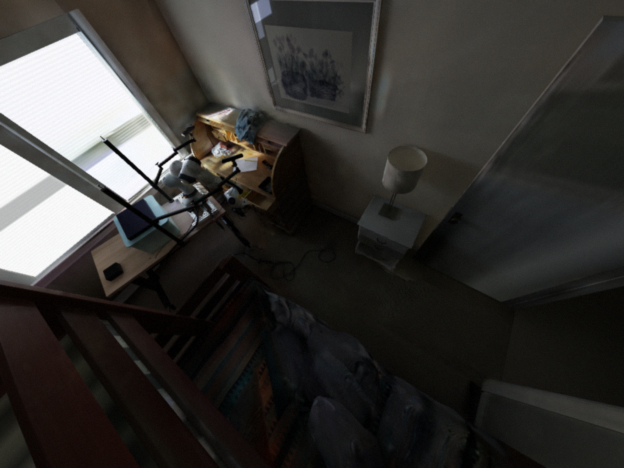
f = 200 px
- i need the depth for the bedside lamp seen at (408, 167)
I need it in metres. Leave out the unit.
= 1.58
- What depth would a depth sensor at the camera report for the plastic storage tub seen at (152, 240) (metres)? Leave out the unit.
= 1.81
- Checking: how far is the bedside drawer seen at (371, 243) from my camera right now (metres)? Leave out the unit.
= 2.05
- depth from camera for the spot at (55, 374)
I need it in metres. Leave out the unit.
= 0.55
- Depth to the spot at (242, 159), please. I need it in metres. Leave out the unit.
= 2.41
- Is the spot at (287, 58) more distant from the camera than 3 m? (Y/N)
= N
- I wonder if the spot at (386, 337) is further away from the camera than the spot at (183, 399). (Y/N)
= Y
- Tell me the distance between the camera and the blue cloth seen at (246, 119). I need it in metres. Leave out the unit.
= 1.93
